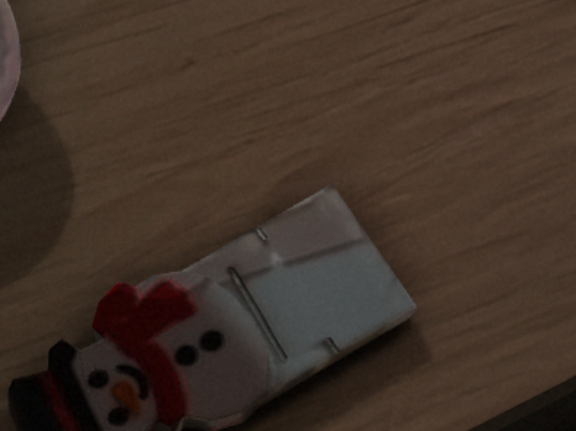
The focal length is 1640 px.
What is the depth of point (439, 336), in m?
0.333
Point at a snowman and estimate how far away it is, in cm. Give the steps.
Pixel: (225, 317)
Endpoints: (14, 428), (384, 258)
Apparent size = √((384 − 14)² + (428 − 258)²) = 407 px
Actual size ≈ 8.1 cm
Depth = focal length × actual size ÷ apparent size = 1640 × 8.1 ÷ 407 = 32.6 cm
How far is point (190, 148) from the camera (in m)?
0.346
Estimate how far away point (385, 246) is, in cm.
33.9
